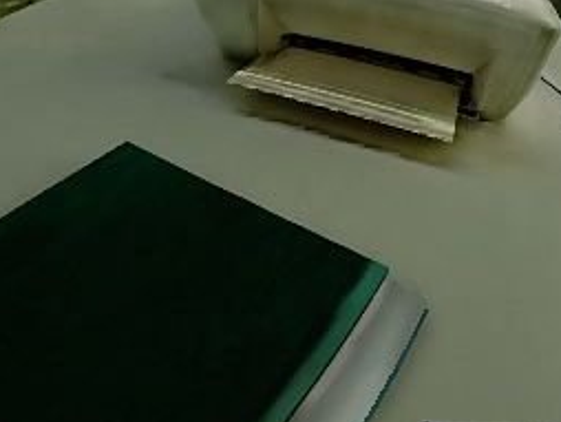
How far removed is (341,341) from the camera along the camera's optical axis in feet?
0.853

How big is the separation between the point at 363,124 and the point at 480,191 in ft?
0.480

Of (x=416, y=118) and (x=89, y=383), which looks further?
(x=416, y=118)

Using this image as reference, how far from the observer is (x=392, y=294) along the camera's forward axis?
0.296 metres

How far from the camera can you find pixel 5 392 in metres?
0.207

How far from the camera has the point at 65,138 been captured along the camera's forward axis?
428mm

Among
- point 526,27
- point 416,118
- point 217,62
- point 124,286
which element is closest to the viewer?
point 124,286

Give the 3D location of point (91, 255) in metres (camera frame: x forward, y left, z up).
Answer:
(0.290, 0.126, -0.033)

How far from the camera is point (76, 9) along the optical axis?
0.754 metres

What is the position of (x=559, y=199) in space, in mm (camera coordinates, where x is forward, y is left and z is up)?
(404, -280, 0)

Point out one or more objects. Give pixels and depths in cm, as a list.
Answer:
- white printer (425,49): 47.1 cm

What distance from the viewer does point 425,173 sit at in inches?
16.68

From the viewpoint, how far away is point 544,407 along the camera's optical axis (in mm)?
247

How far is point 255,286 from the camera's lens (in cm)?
28.6

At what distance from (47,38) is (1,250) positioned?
506mm

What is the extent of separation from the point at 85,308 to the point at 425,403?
0.212 meters

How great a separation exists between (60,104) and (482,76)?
481 mm
